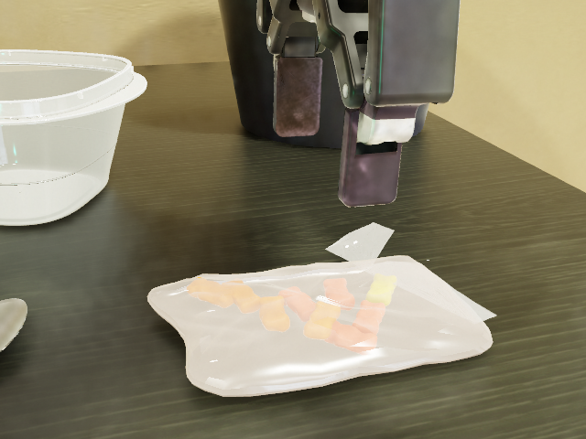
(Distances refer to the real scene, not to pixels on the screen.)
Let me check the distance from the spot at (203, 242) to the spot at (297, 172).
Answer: about 142mm
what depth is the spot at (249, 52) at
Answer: about 597mm
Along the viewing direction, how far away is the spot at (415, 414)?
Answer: about 290mm
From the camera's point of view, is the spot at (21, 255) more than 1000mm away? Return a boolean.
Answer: false
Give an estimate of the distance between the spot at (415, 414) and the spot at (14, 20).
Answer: about 752mm
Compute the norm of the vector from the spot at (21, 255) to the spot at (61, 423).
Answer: about 162mm
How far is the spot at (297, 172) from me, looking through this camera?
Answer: about 555mm
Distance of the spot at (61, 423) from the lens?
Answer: about 282mm
